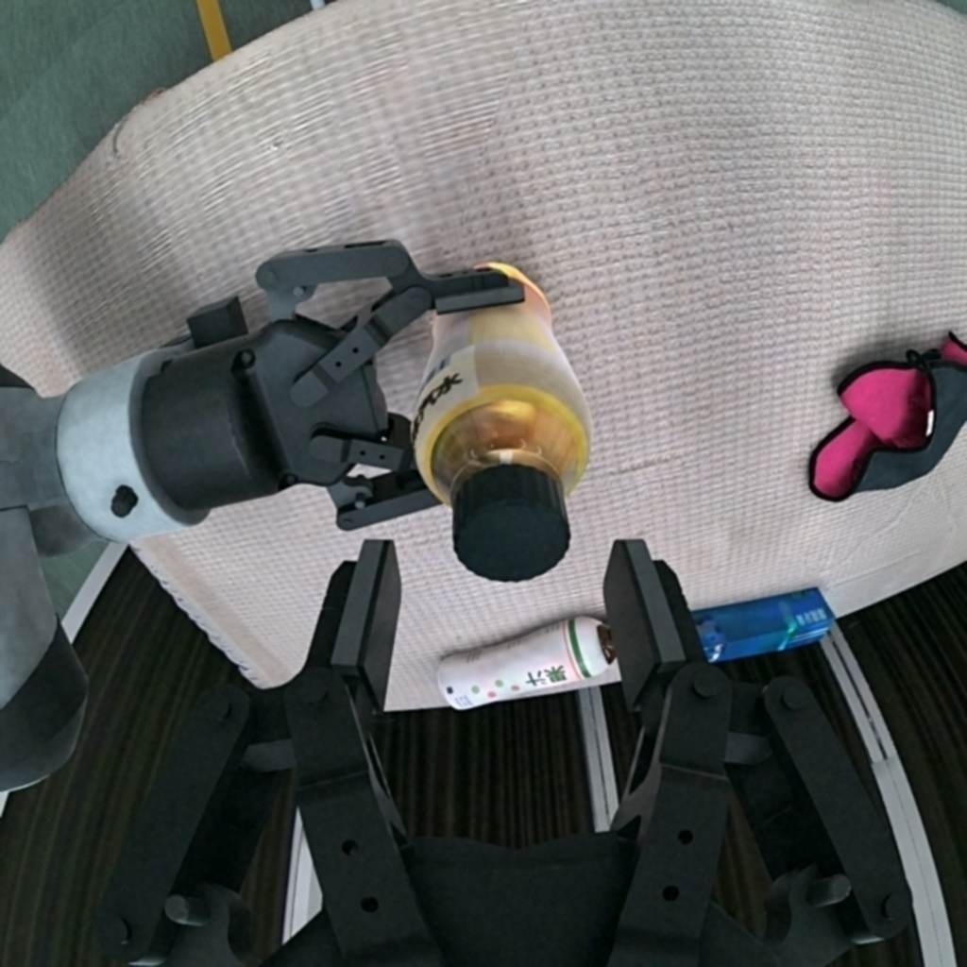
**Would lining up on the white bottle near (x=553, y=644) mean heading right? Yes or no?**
yes

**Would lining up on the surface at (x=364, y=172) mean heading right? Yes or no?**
no

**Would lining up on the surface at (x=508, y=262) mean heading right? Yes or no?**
yes

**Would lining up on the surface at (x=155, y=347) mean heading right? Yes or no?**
no

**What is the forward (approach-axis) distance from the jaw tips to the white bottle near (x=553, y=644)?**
Around 18.0 cm to go.

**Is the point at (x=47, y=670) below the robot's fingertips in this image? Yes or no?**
Yes.

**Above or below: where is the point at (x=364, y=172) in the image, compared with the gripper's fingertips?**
The point at (x=364, y=172) appears above the gripper's fingertips in the image.

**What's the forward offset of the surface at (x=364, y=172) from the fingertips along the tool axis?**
21.6 cm from the fingertips.

